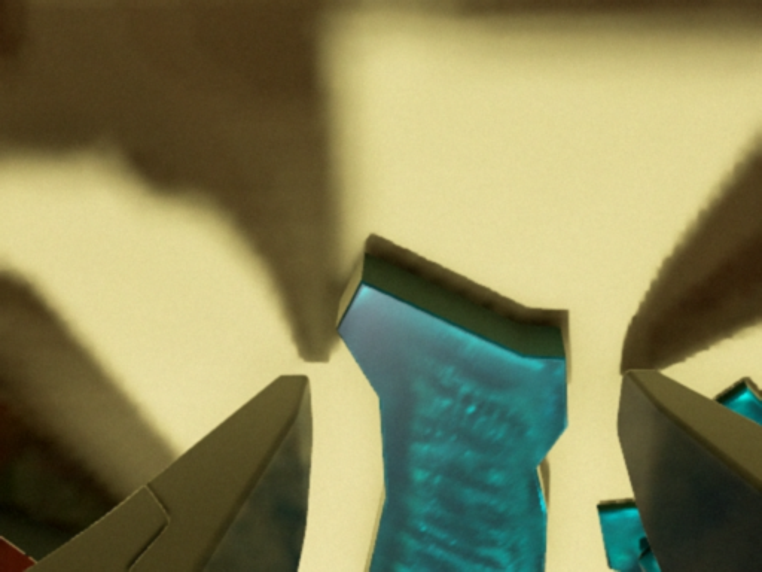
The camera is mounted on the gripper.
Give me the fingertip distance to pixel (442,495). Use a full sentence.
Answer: Distance from the claw tips to pixel (442,495) is estimated at 2.1 cm.
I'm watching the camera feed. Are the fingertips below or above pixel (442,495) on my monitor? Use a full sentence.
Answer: In the photo, the fingertips are above pixel (442,495).
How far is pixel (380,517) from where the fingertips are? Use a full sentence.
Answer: Pixel (380,517) lies roughly 3.1 cm from the fingertips.
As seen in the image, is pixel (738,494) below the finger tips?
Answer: Yes.
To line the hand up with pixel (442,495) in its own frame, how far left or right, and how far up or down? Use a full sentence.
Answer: The alignment correction needed for pixel (442,495) in gripper coordinates is 0.2 cm to the left and 2.0 cm down.
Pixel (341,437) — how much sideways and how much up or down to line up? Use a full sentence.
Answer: In the plane normal to the approach direction, the tool must move to align with pixel (341,437) by 1.8 cm to the left and 1.4 cm down.
